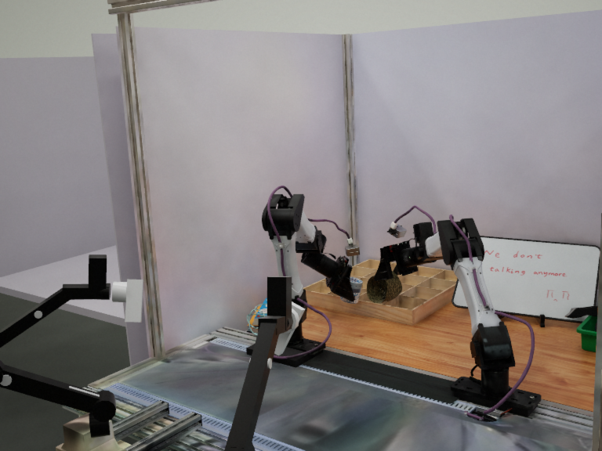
At what distance from the camera does the point at (242, 292) appear in m?
2.27 metres, roughly.
What is the distance between the camera and the point at (429, 63) in m?
The point at (429, 63) sits about 2.41 metres away.
Is the point at (516, 185) farther from the camera than the point at (474, 236)?
Yes
The point at (281, 86) — depth in m?
Somewhere near 2.34 metres.
Is the point at (449, 149) more distant from the camera than 6 metres?
No
From the camera, how far is the point at (547, 121) in m?
It's about 2.20 metres away.
Let me check the distance from the point at (474, 236) to the point at (516, 185). [m]
Looks like 0.64 metres.
Checking: how far is the point at (281, 86) from the point at (242, 292) in m?
0.71 metres
